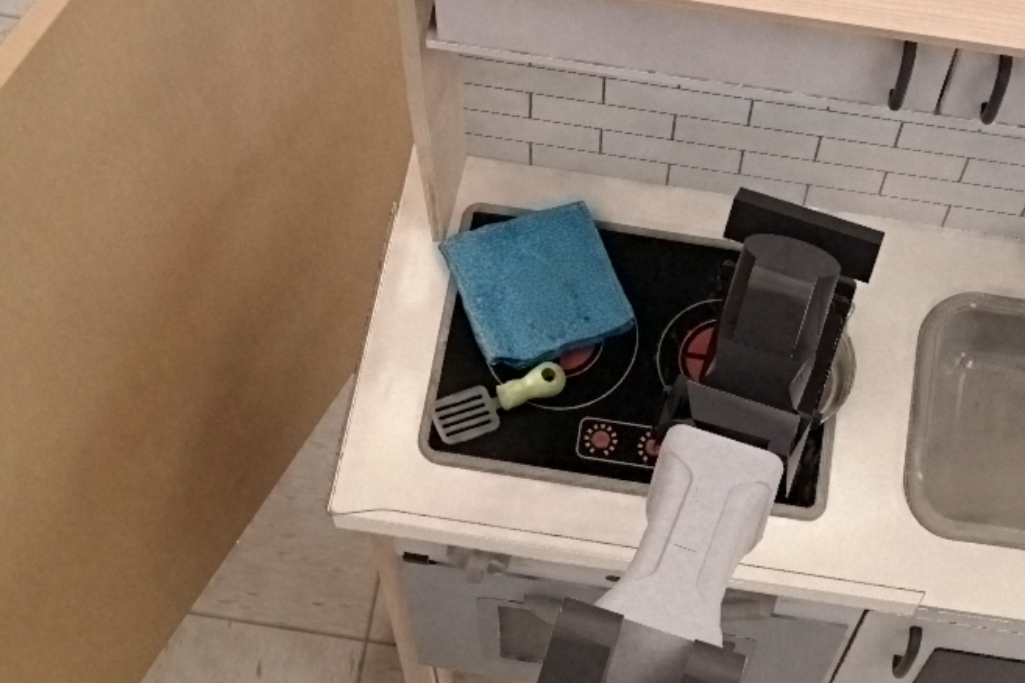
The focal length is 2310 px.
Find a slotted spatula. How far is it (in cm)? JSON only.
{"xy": [528, 387], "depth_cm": 156.8}
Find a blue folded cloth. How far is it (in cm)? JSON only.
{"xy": [553, 272], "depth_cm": 160.7}
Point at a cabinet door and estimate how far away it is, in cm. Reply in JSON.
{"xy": [980, 668], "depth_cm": 169.5}
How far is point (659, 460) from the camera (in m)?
1.227
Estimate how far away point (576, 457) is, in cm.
156.9
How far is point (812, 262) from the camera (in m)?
1.301
